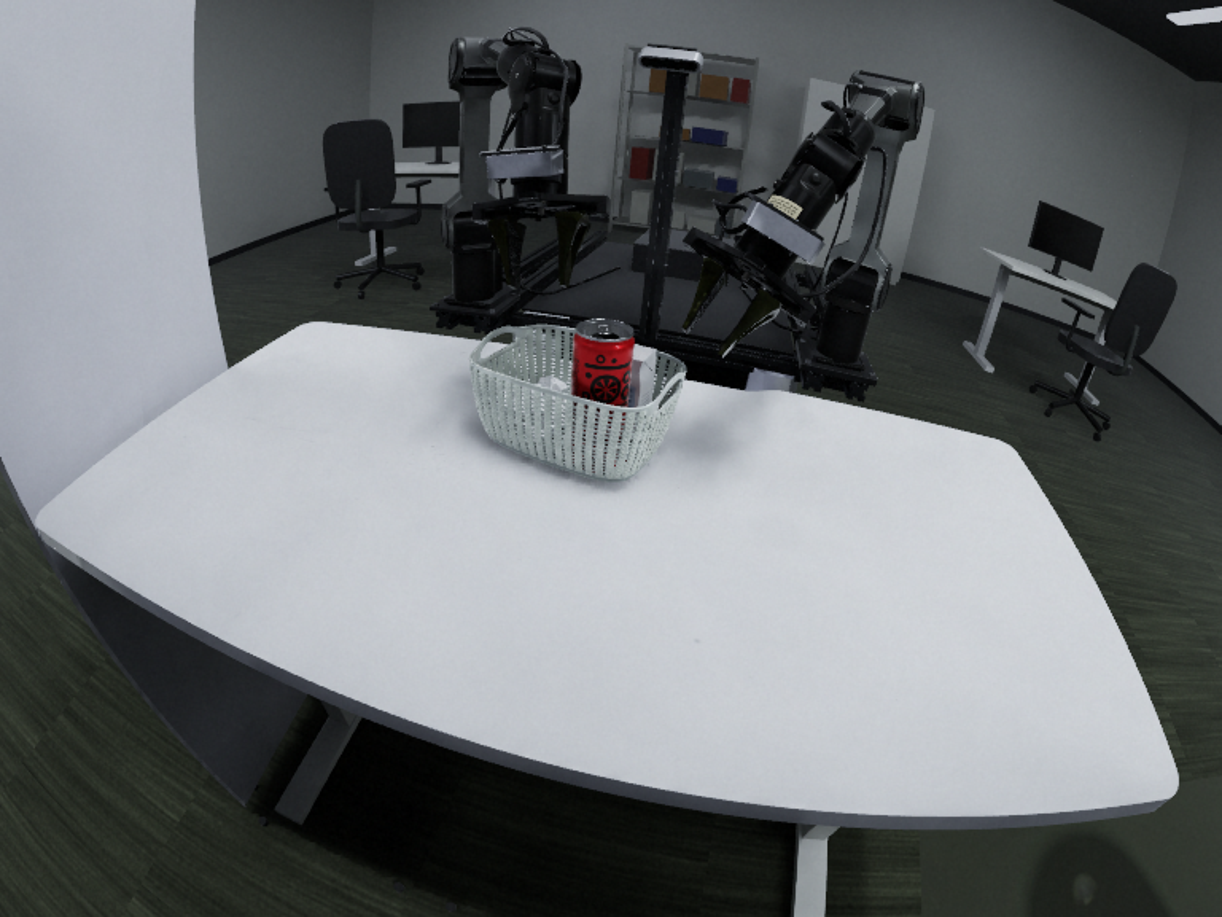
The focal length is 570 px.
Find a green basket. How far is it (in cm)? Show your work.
Location: (544, 451)
Endpoints: (471, 374), (667, 426)
Size in pixels = √((667 - 471)² + (426 - 374)²) = 203 px
True size ≈ 20.7 cm
Depth = focal length × true size / size in pixels = 570 × 20.7 / 203 = 58.1 cm
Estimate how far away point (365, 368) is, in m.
0.744
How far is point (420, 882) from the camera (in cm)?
77.2
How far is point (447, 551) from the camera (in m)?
0.466
